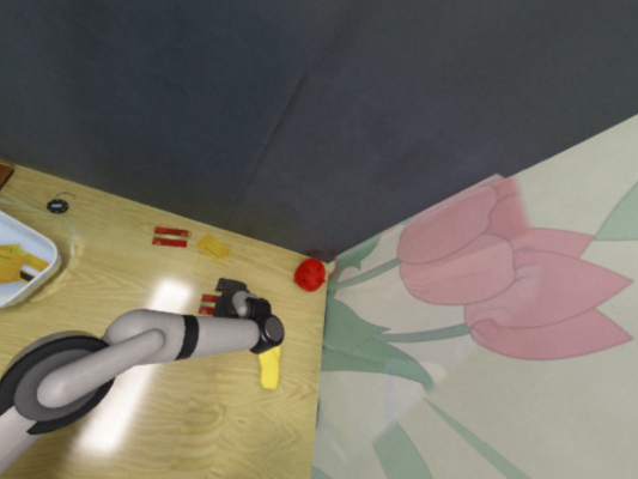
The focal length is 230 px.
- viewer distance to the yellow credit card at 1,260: 0.411 m
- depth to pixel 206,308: 0.611 m
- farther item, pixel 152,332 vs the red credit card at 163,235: the red credit card at 163,235
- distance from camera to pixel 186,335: 0.303 m
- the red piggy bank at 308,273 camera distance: 0.735 m
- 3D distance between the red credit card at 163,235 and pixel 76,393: 0.505 m
